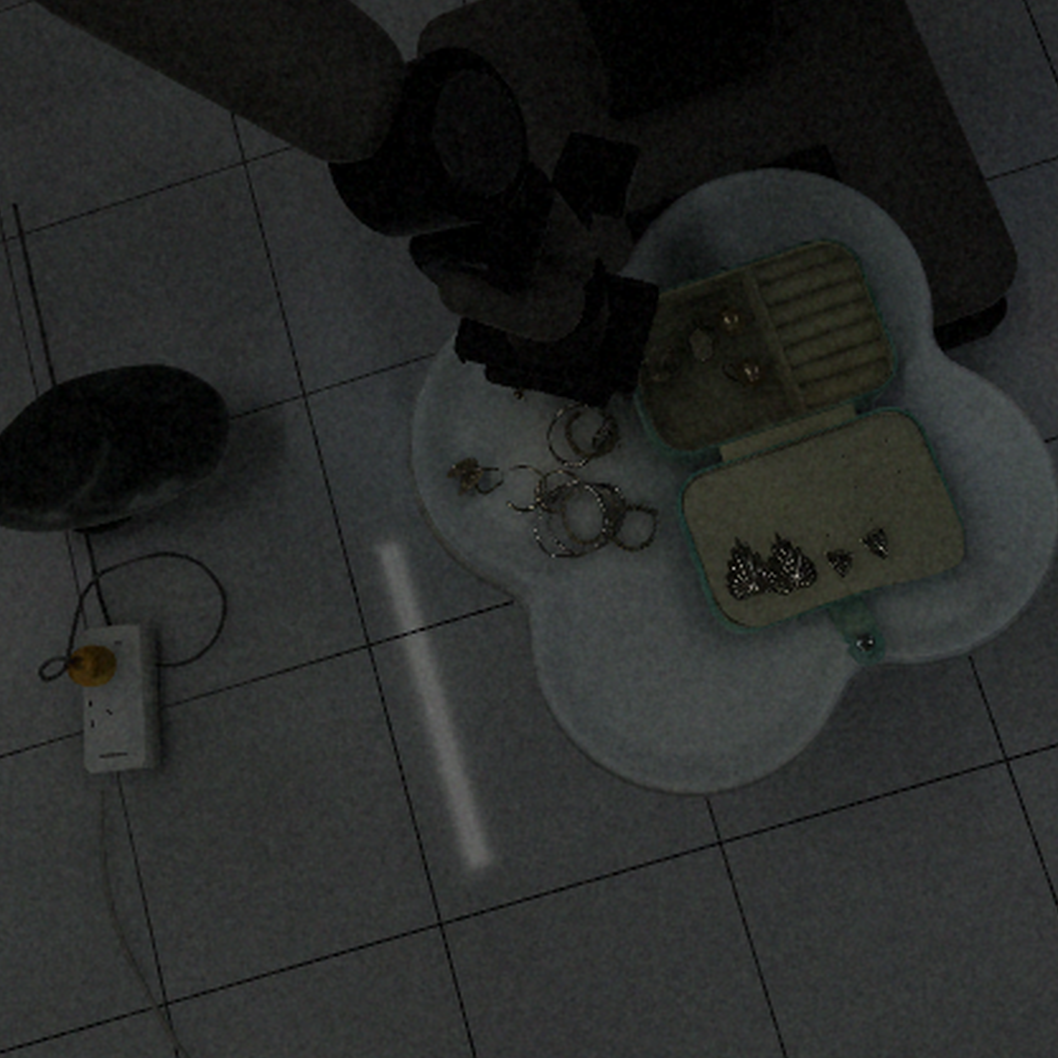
the white power strip camera depth ... 111.4 cm
breadth of the open jewelry box @ column 827, row 349 ... 5.9 cm
the open jewelry box @ column 827, row 349 maximum length ... 9.4 cm
